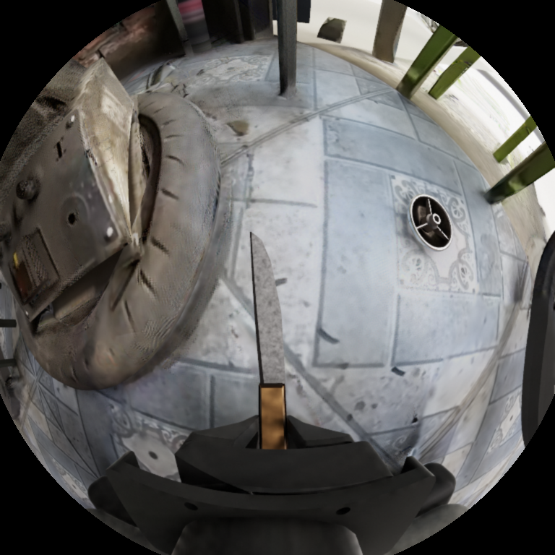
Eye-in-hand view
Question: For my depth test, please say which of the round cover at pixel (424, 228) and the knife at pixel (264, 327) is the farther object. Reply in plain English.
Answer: The round cover is farther.

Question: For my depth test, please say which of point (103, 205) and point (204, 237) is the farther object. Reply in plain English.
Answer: Point (204, 237) is farther.

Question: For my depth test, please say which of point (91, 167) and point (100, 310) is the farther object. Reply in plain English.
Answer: Point (100, 310) is farther.

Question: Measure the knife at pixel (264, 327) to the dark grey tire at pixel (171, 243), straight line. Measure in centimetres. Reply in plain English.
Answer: My estimate is 9.4 centimeters.

